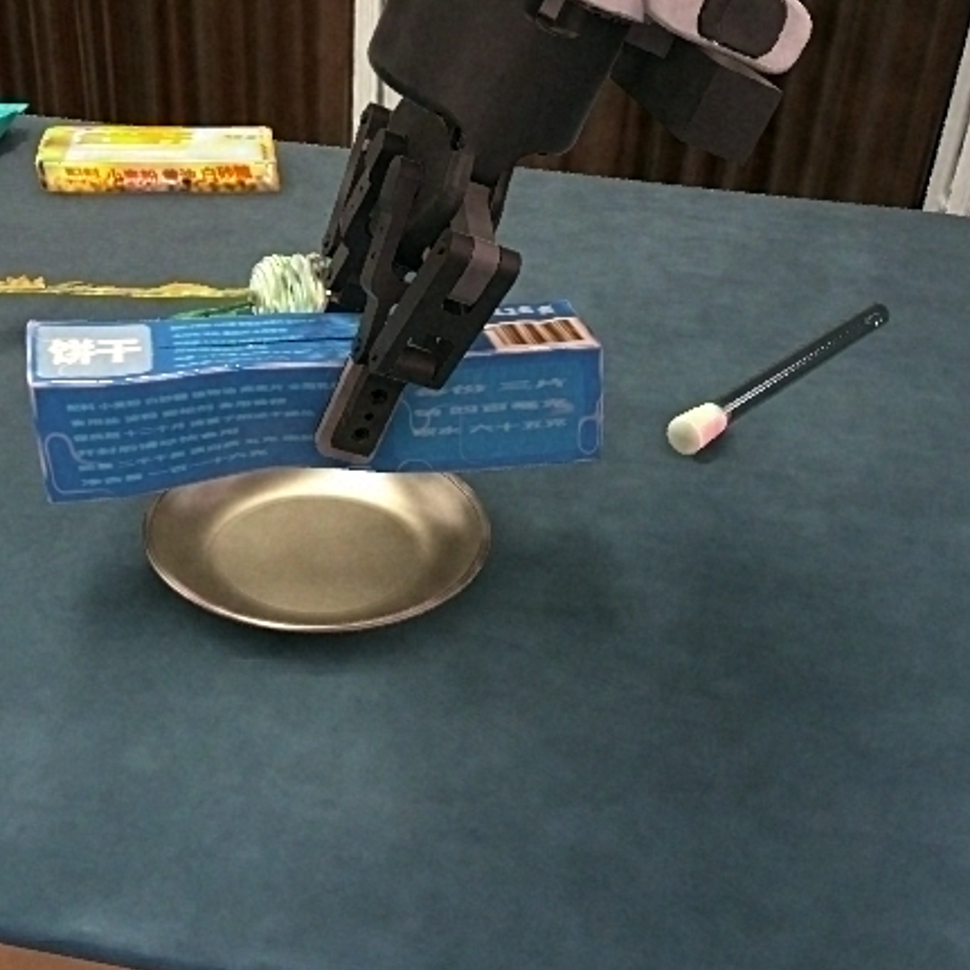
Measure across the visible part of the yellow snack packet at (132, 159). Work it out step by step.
True size ~ 14.8 cm
Opposite edges: (36, 159), (274, 159)
Size in pixels = 274 - 36 = 238 px
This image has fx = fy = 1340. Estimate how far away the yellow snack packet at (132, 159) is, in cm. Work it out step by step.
Depth = focal length * true size / size in pixels = 1340 * 14.8 / 238 = 83.3 cm
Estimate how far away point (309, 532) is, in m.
0.547
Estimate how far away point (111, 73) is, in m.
1.029
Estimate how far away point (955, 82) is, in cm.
102.0
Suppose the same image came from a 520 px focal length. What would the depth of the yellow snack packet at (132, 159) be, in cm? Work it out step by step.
Depth = focal length * true size / size in pixels = 520 * 14.8 / 238 = 32.3 cm
